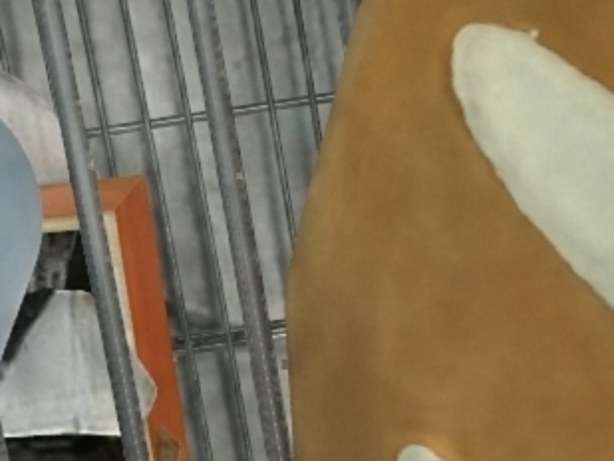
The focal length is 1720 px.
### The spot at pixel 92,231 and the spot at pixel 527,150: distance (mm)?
Approx. 77 millimetres

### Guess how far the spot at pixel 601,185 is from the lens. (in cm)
Approx. 18.5 centimetres

